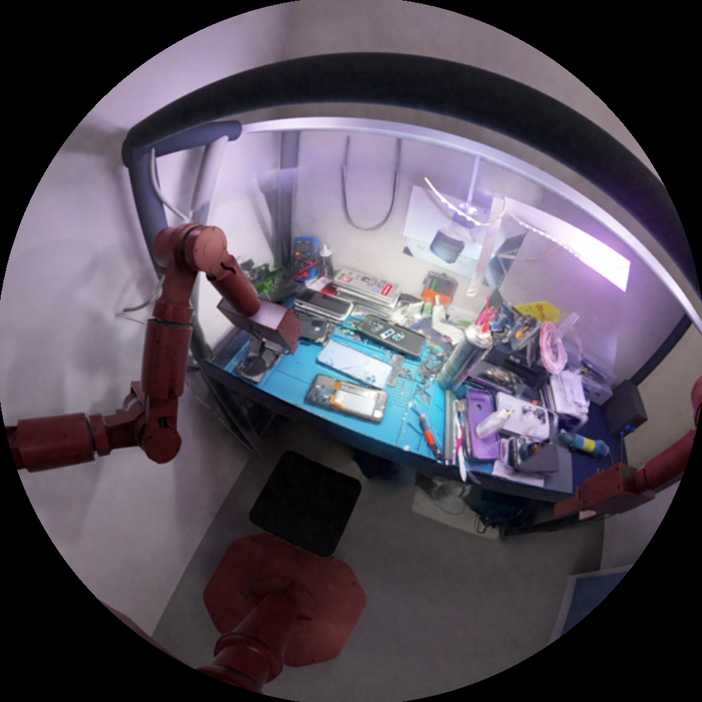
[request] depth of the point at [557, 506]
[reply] 24.1 cm
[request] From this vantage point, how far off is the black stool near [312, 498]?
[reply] 68.4 cm
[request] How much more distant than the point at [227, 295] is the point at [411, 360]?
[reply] 28.4 cm
